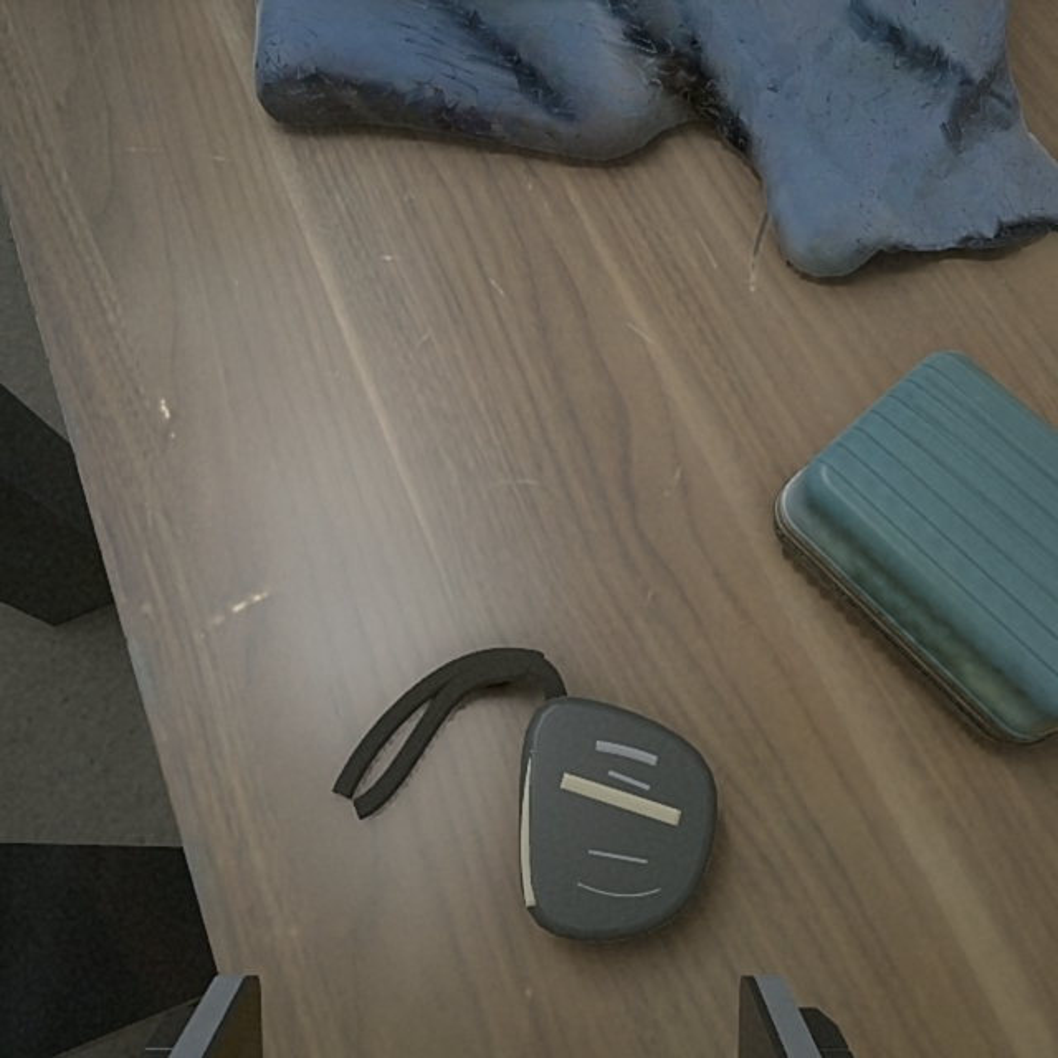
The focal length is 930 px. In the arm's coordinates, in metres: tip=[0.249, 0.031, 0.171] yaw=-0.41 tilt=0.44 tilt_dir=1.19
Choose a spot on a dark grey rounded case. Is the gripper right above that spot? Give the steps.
Dark grey rounded case: at (617, 772)
Where the gripper would land: (517, 942)
Offset right in the image ≈ 0.030 m
Offset up in the image ≈ 0.049 m
Image right, in the arm's axes = (cos(yaw), sin(yaw)) = (cos(-0.41), sin(-0.41)) = (0.917, -0.399)
Image up, in the arm's axes = (-sin(yaw), cos(yaw)) = (0.399, 0.917)
Move = offset right · image right + offset up · image up = 0.030 · (0.917, -0.399) + 0.049 · (0.399, 0.917) = (0.047, 0.033) m
Goal = tip + move = (0.249, 0.031) + (0.047, 0.033) = (0.296, 0.064) m
Distance to move = √(0.047² + 0.033²) = 0.057 m
Lined up (within 0.02 m)? 0.057 ≥ 0.02, so no
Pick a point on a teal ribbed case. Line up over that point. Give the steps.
Teal ribbed case: at (967, 706)
Where the gripper would land: (517, 942)
Offset right in the image ≈ 0.143 m
Offset up in the image ≈ 0.070 m
Image right, in the arm's axes = (cos(yaw), sin(yaw)) = (cos(-0.41), sin(-0.41)) = (0.917, -0.399)
Image up, in the arm's axes = (-sin(yaw), cos(yaw)) = (0.399, 0.917)
Move = offset right · image right + offset up · image up = 0.143 · (0.917, -0.399) + 0.070 · (0.399, 0.917) = (0.159, 0.007) m
Goal = tip + move = (0.249, 0.031) + (0.159, 0.007) = (0.408, 0.038) m
Distance to move = √(0.159² + 0.007²) = 0.159 m
Lined up before the move (within 0.02 m)? 0.159 ≥ 0.02, so no
